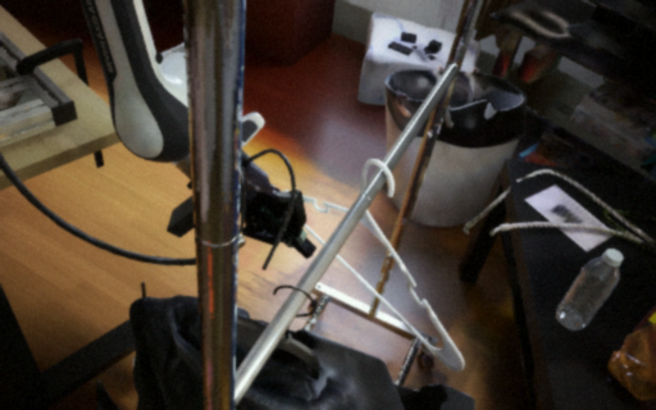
Tell me how far into the scene the spot at pixel x=557, y=365 sits, measured from the camera. [m]
1.06 meters
I wonder if the paper card near x=543, y=200 is further away from the camera than the clear water bottle near x=597, y=290. Answer yes or no.
yes
What's the as-the-crow-flies distance from the paper card near x=543, y=200 to the spot at pixel x=618, y=259 in m?
0.39 meters
